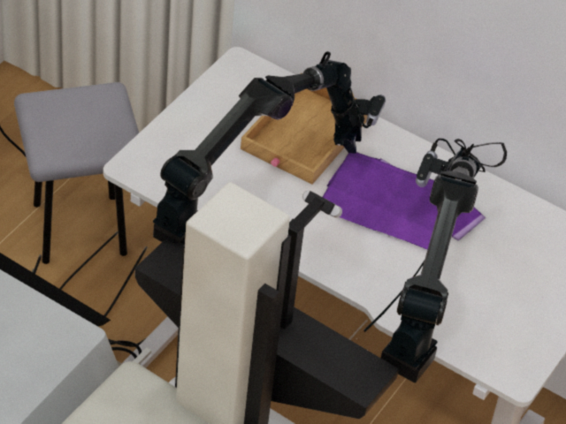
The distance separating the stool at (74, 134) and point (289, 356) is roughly 4.3 ft.
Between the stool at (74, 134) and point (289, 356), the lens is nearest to point (289, 356).
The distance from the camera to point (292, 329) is 12.5 ft.
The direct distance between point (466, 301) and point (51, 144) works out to 4.3 ft.
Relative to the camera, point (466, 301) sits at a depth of 13.5 ft.
